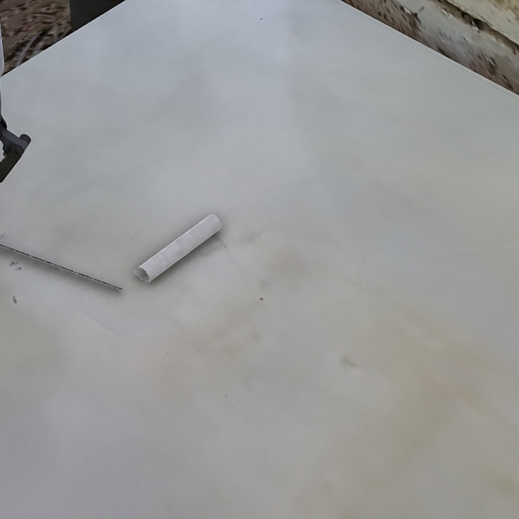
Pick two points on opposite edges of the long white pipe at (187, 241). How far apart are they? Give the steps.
Physical span ~ 11.0 cm
Edges: (139, 277), (218, 219)
Span in the image = sqrt((218 - 139)**2 + (277 - 219)**2) = 98 px
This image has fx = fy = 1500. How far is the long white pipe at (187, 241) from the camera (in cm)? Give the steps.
Distance = focal length * physical span / span in the image = 1500 * 11.0 / 98 = 168.4 cm
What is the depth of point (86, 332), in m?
1.523
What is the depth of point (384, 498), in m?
1.397
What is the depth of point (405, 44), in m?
1.854
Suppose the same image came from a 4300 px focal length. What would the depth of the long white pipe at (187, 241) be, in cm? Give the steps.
Distance = focal length * physical span / span in the image = 4300 * 11.0 / 98 = 482.7 cm
